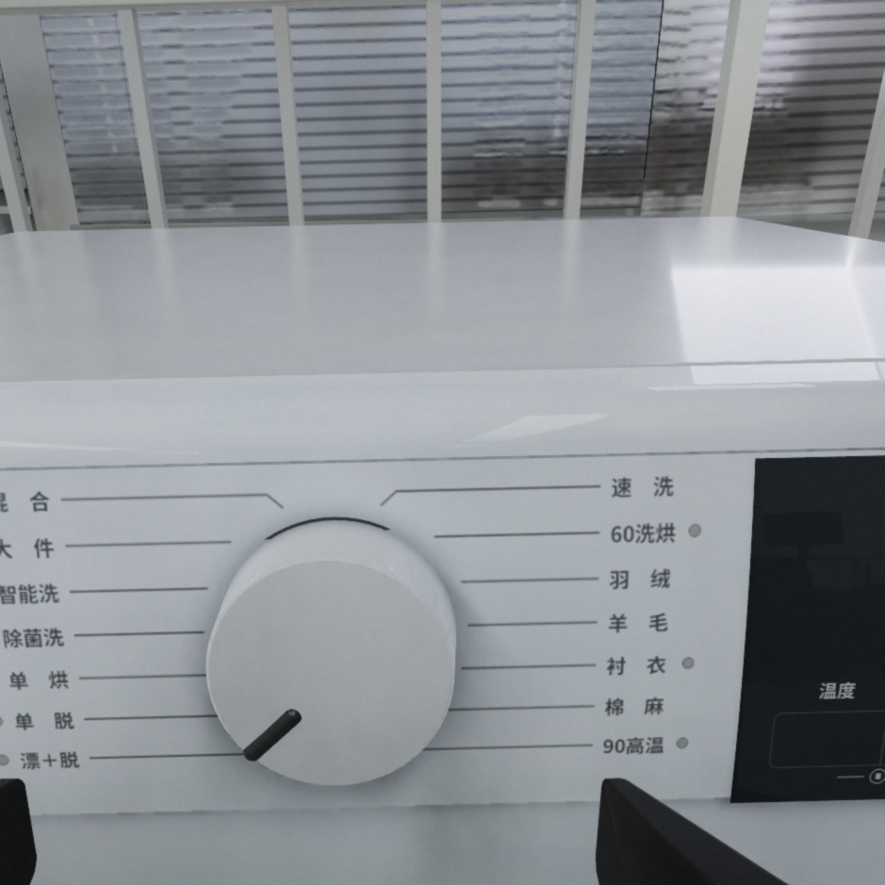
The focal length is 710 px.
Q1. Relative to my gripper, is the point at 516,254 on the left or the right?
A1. right

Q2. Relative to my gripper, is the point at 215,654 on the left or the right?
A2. left

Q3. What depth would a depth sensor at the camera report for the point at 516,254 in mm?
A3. 391

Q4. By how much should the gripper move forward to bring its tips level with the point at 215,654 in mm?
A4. 50

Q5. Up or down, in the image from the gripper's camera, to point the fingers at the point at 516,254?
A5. up

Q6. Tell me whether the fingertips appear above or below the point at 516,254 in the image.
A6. below

